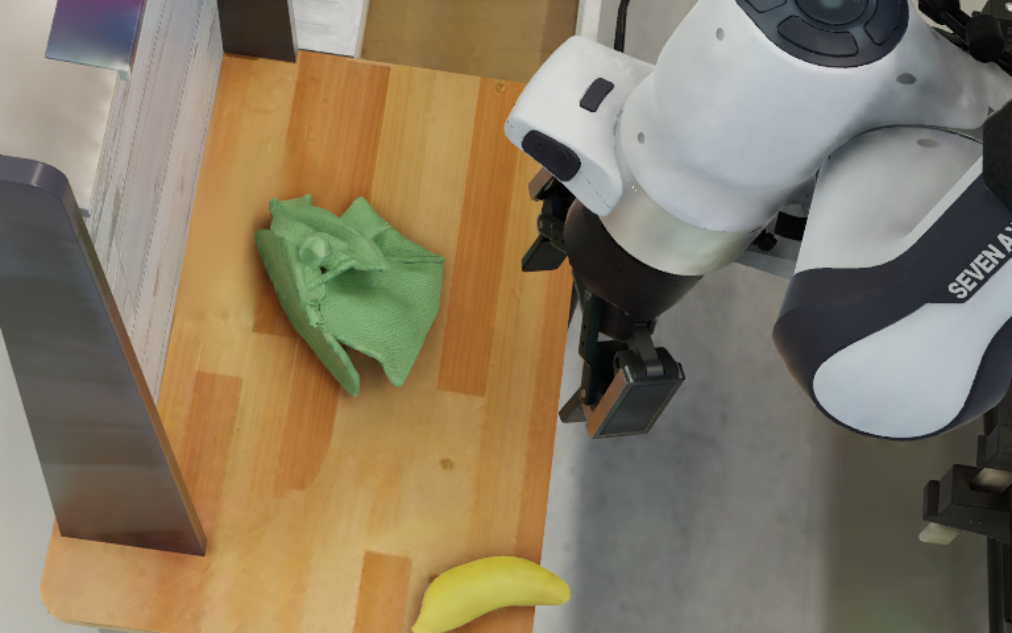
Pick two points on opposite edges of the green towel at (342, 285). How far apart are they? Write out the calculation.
Physical size ≈ 12.5 cm
Endpoints: (264, 228), (422, 344)
Apparent size = √((422 - 264)² + (344 - 228)²) = 196 px
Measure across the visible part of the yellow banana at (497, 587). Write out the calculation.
Physical size ≈ 8.2 cm
Endpoints: (421, 605), (554, 574)
Apparent size = √((554 - 421)² + (605 - 574)²) = 137 px
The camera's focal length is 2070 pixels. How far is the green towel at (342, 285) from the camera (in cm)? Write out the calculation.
Depth = focal length · physical size / apparent size = 2070 · 12.5 / 196 = 132.0 cm
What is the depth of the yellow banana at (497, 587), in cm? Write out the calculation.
Depth = focal length · physical size / apparent size = 2070 · 8.2 / 137 = 123.9 cm
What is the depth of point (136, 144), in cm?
109.8
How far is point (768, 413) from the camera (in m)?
1.917
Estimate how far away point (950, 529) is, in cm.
122.7
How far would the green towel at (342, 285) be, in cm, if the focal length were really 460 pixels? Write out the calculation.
Depth = focal length · physical size / apparent size = 460 · 12.5 / 196 = 29.3 cm
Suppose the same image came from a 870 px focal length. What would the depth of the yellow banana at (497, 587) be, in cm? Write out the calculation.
Depth = focal length · physical size / apparent size = 870 · 8.2 / 137 = 52.1 cm
